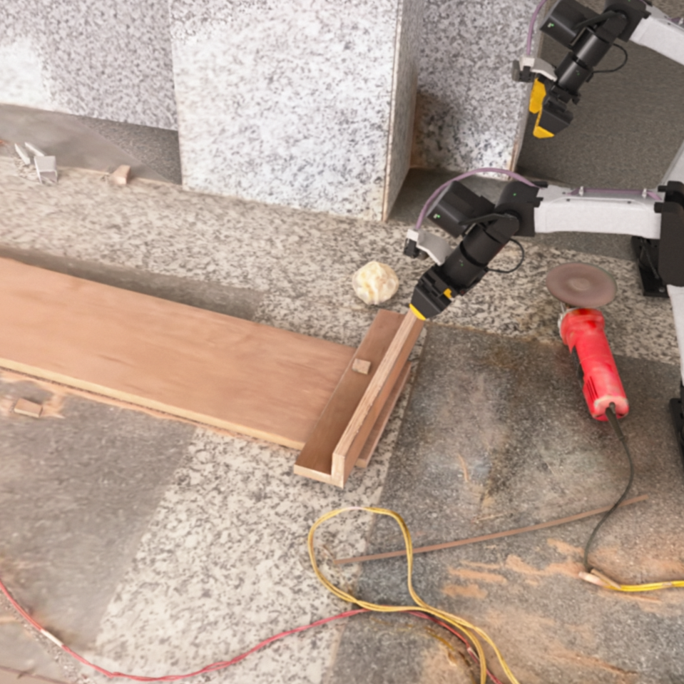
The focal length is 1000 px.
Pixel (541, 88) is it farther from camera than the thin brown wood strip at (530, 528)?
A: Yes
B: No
A

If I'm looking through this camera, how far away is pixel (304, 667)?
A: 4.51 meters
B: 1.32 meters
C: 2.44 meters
B

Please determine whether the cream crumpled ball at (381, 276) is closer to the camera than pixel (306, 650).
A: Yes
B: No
B

